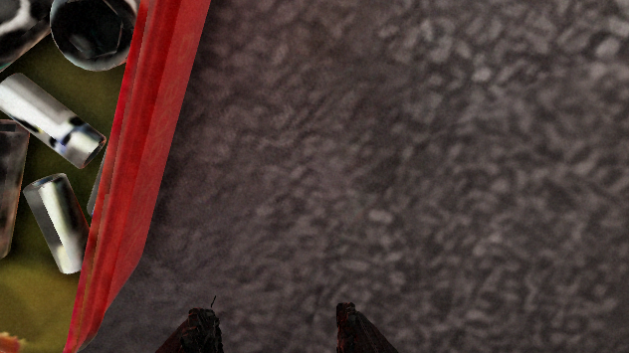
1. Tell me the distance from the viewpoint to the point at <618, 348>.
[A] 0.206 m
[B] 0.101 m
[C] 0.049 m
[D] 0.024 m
A
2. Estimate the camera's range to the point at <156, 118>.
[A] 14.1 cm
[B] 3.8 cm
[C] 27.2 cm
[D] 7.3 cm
A
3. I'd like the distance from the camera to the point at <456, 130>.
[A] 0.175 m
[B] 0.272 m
A
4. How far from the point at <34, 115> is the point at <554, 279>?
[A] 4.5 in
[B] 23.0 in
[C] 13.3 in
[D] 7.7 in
D
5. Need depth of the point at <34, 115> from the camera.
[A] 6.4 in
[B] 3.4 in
A
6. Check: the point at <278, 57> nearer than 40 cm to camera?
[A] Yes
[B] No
A
